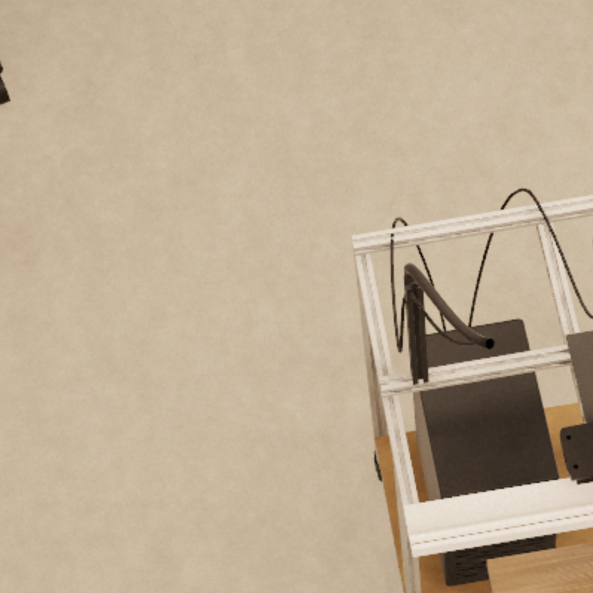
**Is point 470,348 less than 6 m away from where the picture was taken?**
yes

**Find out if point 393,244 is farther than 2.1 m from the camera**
yes

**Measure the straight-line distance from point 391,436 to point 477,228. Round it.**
Straight line: 0.3 m.

